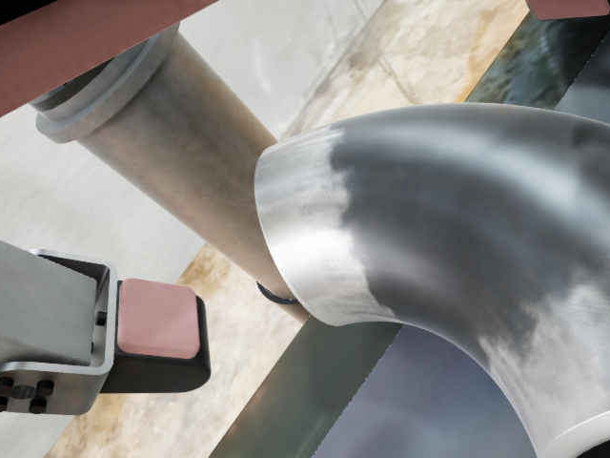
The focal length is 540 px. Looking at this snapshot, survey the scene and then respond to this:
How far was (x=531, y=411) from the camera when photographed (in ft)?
0.576

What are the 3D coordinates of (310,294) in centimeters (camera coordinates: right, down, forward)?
(0.3, 3.2, 27.0)

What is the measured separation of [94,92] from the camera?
1.509 feet

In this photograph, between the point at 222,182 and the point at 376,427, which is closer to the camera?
the point at 376,427

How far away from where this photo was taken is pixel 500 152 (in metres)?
0.203

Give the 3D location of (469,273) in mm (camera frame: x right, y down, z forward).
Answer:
(59, 16, 197)

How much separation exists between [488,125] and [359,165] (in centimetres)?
5.7

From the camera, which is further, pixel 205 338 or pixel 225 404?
pixel 225 404

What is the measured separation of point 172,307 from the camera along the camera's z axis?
0.472 ft

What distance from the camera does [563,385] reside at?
16.0 cm

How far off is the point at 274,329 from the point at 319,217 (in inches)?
72.60

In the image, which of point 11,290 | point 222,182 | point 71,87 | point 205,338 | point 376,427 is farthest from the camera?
point 222,182

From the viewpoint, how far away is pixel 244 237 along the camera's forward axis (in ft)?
2.007

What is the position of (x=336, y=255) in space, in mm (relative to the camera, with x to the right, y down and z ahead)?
(15, 12, 250)

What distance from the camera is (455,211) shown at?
0.204 meters

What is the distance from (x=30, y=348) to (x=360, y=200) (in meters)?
0.151

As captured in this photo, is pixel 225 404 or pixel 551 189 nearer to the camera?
pixel 551 189

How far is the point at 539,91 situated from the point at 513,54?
48 millimetres

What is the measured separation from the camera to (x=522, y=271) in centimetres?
17.8

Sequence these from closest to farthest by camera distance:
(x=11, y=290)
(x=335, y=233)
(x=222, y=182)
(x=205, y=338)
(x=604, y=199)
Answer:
(x=11, y=290)
(x=205, y=338)
(x=604, y=199)
(x=335, y=233)
(x=222, y=182)

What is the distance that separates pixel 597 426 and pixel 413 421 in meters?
0.142

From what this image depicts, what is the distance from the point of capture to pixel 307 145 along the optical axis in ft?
0.896

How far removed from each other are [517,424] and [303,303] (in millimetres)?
115
